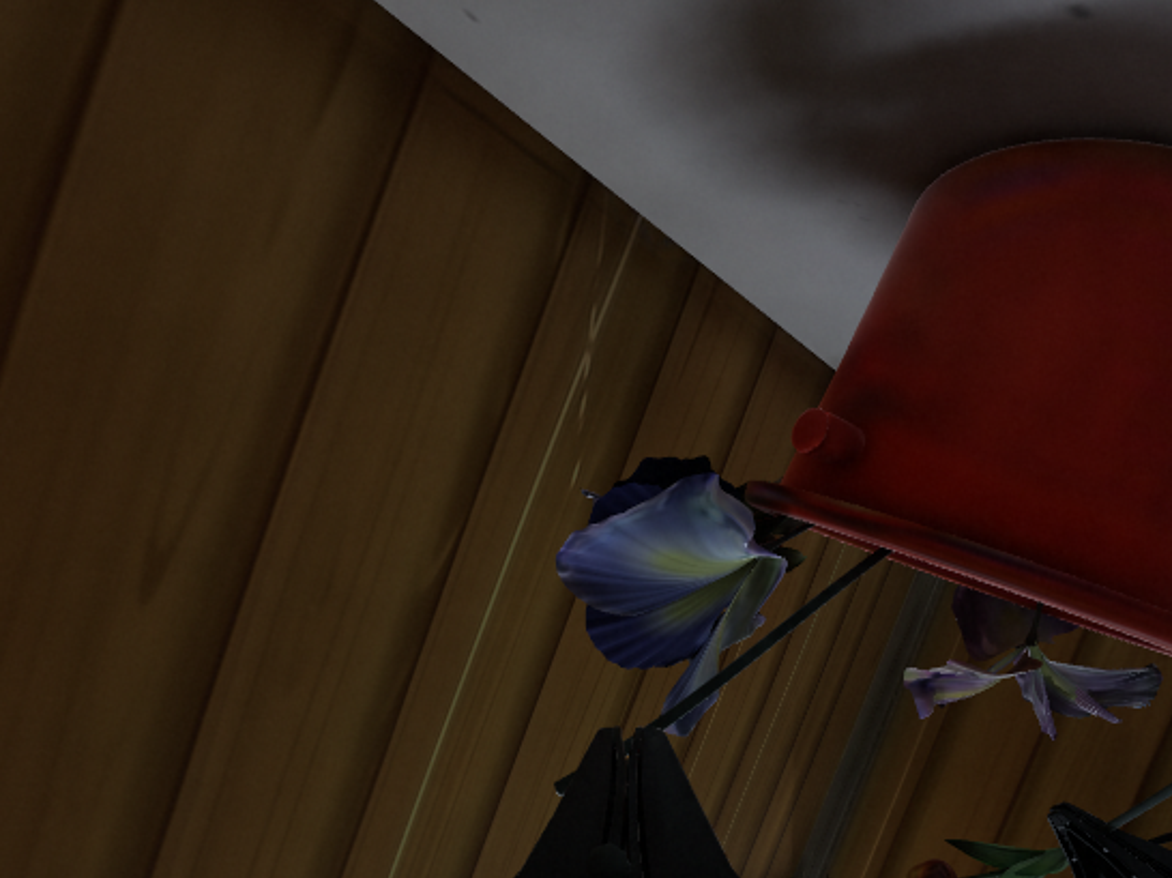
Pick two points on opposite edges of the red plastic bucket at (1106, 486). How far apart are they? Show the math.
Real size ≈ 15.9 cm
Opposite edges: (985, 592), (1135, 142)
Size in pixels = sqrt((1135 - 985)^2 + (592 - 142)^2) = 474 px
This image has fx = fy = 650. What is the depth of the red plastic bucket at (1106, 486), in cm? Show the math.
Distance from the camera = focal length * real size / size in pixels = 650 * 15.9 / 474 = 21.8 cm
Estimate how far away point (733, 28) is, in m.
0.24
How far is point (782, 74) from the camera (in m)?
0.25
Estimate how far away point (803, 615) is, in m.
0.22
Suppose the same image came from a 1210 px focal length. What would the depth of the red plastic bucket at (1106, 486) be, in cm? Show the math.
Distance from the camera = focal length * real size / size in pixels = 1210 * 15.9 / 474 = 40.6 cm
